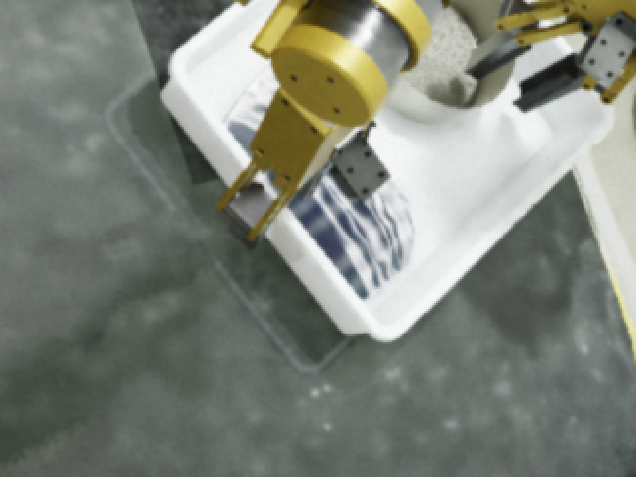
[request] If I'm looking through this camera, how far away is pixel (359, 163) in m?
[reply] About 1.63 m.
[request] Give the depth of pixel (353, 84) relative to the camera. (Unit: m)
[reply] Maybe 1.36 m.
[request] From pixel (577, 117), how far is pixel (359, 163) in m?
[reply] Close to 0.37 m.
